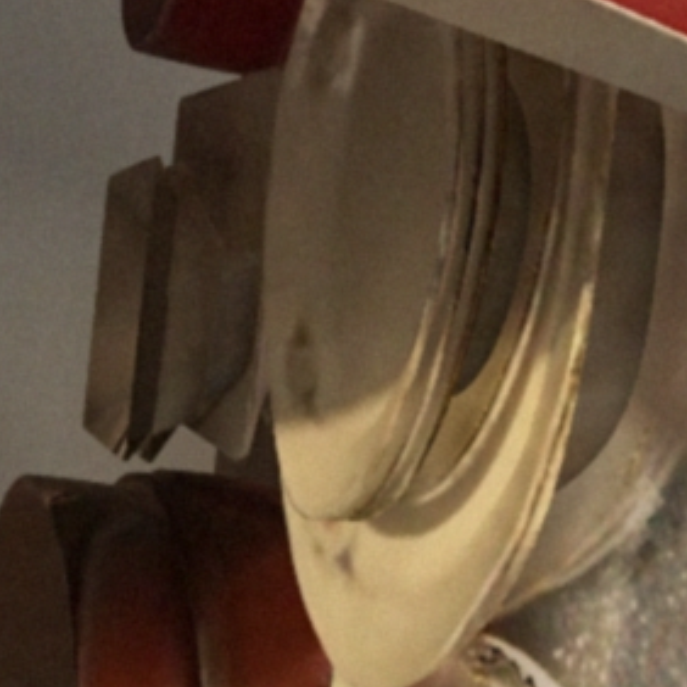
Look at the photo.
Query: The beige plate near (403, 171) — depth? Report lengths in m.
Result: About 0.298 meters
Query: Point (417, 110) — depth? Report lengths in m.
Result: About 0.294 meters
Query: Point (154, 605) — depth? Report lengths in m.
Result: About 0.354 meters
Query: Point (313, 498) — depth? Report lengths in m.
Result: About 0.289 meters
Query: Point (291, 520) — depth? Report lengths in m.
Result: About 0.356 meters
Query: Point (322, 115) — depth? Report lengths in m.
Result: About 0.336 meters
